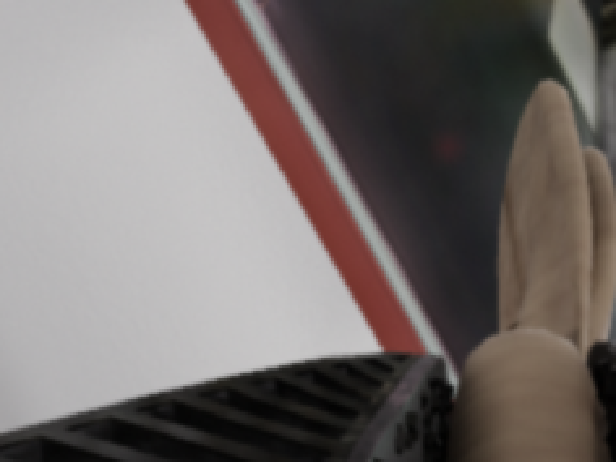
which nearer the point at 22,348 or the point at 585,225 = The point at 585,225
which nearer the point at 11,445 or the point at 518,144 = The point at 11,445
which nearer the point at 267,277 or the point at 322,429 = The point at 322,429
